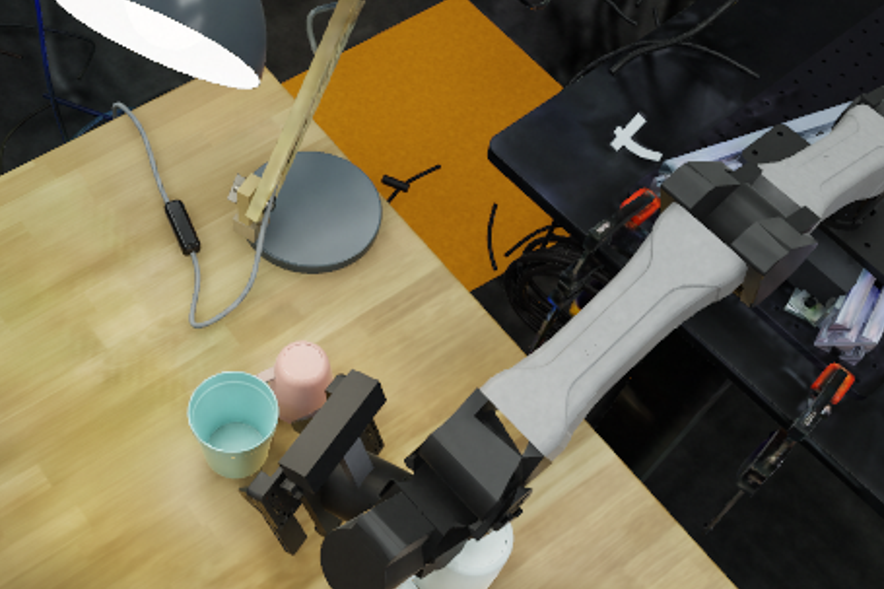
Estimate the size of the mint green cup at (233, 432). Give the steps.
Real size: about 9.3 cm
Edges: (233, 371), (233, 477)
Size in the image = 477 - 371 = 106 px
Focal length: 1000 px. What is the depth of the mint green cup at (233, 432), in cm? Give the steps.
Depth = focal length * real size / size in the image = 1000 * 9.3 / 106 = 87.7 cm
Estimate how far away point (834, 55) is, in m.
1.131
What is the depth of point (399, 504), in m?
0.683
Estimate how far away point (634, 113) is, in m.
1.092
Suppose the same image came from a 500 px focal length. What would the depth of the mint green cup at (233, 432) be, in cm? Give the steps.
Depth = focal length * real size / size in the image = 500 * 9.3 / 106 = 43.9 cm
